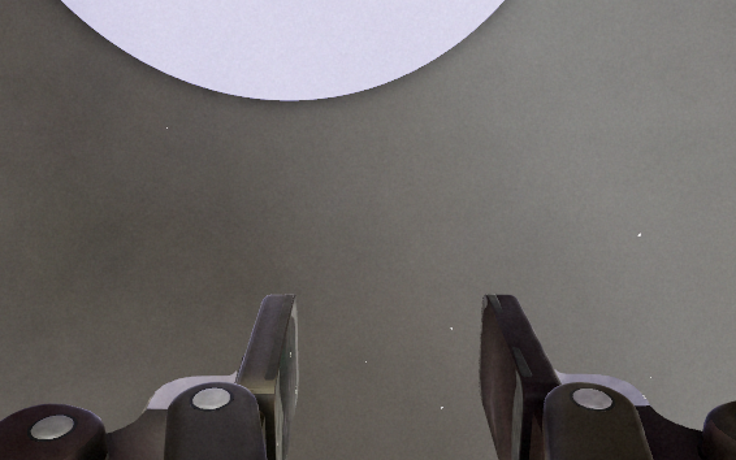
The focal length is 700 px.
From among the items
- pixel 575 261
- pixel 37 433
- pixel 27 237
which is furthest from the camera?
pixel 575 261

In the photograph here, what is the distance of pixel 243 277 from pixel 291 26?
0.442ft

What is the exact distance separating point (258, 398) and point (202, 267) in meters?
0.28

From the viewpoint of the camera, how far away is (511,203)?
1.212 ft

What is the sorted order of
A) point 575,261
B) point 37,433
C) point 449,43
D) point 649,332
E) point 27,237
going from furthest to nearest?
point 649,332, point 575,261, point 27,237, point 449,43, point 37,433

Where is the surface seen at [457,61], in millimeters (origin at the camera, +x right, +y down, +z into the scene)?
(43, -81, 334)

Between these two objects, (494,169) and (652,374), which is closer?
(494,169)

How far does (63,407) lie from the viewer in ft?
0.29

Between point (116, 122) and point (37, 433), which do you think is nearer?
point (37, 433)

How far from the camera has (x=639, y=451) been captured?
0.08 m

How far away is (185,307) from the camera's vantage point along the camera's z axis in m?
0.38

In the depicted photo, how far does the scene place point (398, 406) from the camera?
0.42 metres

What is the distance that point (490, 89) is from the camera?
34.2 centimetres

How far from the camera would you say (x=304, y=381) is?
40.5 centimetres

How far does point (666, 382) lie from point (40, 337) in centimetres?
36.8

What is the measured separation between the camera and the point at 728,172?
37.5cm

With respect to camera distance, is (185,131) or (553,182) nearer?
(185,131)

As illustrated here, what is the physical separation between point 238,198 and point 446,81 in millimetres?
119

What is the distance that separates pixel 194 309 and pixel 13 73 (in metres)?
0.15

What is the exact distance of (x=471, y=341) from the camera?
1.328 ft

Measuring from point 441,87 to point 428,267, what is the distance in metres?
0.10

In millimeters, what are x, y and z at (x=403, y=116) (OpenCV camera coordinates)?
(18, -56, 343)

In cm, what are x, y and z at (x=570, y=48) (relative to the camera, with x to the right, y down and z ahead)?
(9.7, -8.8, 33.7)
